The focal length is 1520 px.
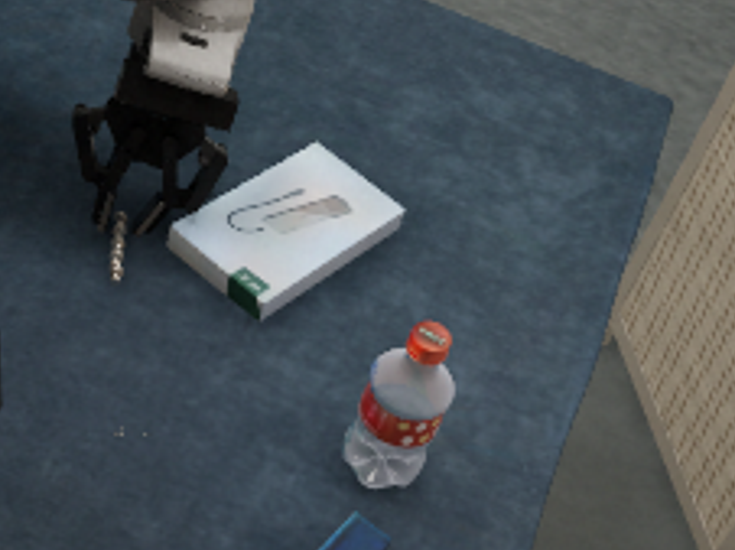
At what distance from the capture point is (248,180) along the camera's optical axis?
1.37 meters

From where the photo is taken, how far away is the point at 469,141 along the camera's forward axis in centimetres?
148.8

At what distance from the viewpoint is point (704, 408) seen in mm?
2092

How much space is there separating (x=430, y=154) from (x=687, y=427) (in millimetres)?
844

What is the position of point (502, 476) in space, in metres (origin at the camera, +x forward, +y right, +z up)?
(1.201, 0.107, -0.159)

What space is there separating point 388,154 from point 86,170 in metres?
0.33

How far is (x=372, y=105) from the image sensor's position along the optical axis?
148.9cm

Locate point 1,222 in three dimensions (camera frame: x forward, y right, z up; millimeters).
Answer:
(1257, -304, 43)

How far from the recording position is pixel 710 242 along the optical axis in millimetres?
2091

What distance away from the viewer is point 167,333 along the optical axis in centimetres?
121.8

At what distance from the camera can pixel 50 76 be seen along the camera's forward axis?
1401 millimetres

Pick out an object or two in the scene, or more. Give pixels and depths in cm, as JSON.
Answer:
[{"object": "clear bottle", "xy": [417, 392], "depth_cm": 108.5}]

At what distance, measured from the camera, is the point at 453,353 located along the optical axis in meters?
1.28
